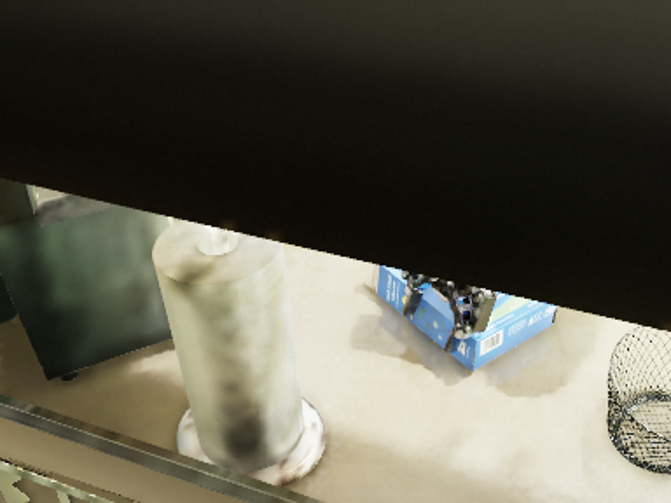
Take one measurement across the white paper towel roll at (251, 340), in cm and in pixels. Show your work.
True size ≈ 12.4 cm
Endpoints: (176, 350), (293, 336)
Apparent size = √((293 − 176)² + (350 − 336)²) = 118 px
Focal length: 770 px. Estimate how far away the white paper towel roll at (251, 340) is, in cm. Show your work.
Depth = focal length × true size / apparent size = 770 × 12.4 / 118 = 80.9 cm
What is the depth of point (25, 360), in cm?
108.0
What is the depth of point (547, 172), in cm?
45.9
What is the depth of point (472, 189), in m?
0.485
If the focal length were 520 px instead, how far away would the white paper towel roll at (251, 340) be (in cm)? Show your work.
Depth = focal length × true size / apparent size = 520 × 12.4 / 118 = 54.6 cm
